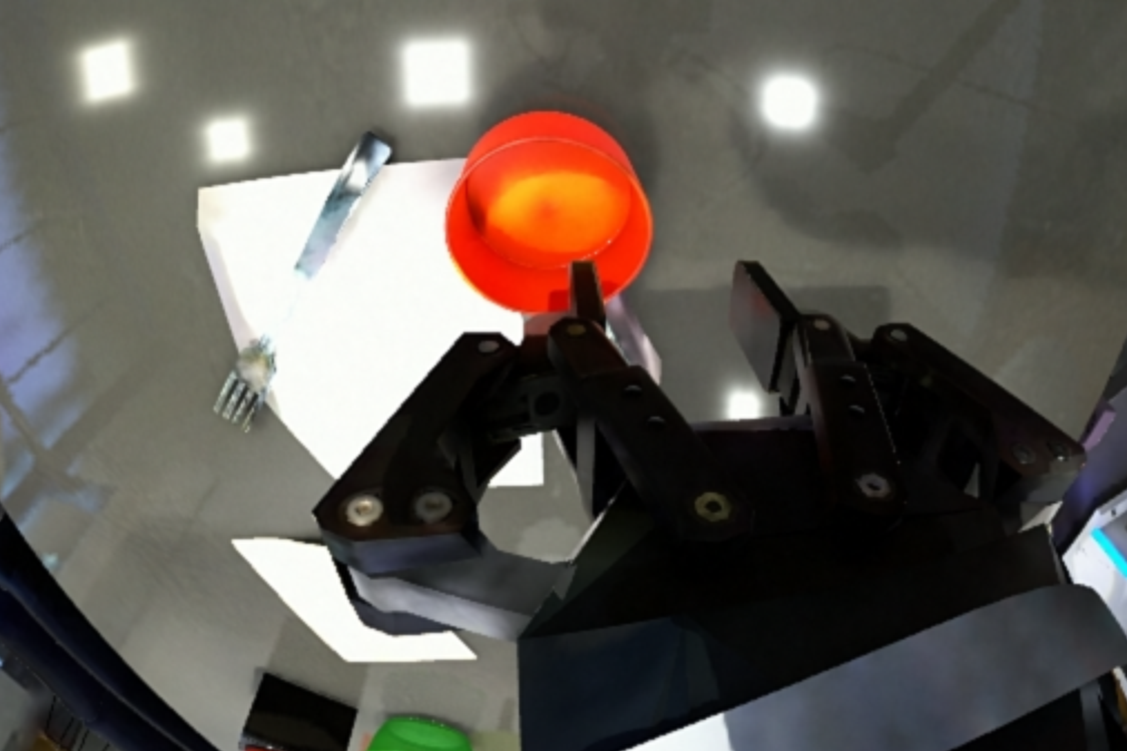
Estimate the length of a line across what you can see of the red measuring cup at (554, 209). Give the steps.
True size ≈ 7.0 cm
Edges: (445, 234), (643, 190)
Apparent size = sqrt((643 - 445)^2 + (234 - 190)^2) = 203 px
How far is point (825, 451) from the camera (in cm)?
8.8
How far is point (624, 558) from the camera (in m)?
0.076
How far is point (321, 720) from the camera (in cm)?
46.2
